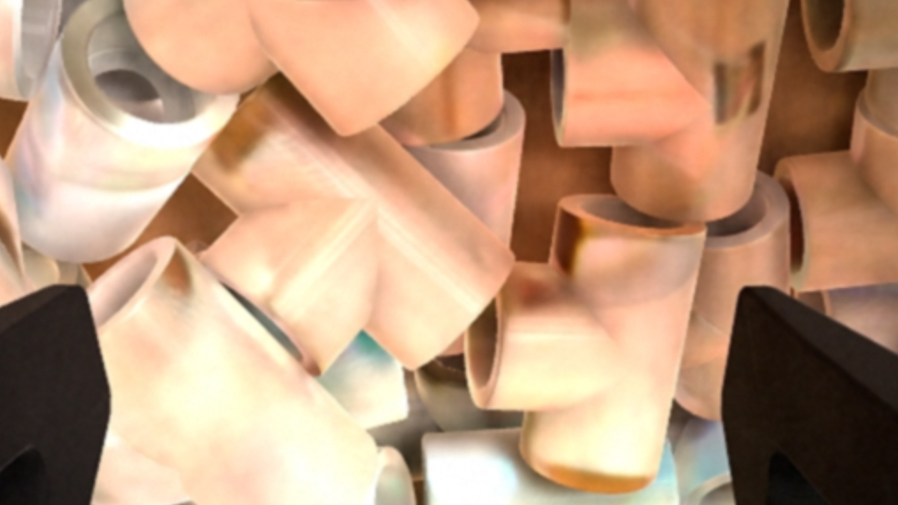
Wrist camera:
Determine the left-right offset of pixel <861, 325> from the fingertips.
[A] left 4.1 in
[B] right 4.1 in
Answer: B
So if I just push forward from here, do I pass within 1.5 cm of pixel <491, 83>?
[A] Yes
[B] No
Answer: B
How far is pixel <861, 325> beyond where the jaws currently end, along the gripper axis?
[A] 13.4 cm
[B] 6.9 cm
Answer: A
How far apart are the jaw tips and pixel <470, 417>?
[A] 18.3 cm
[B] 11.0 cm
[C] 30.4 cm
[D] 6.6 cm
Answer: A
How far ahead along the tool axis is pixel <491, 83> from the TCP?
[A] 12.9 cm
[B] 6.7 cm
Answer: A
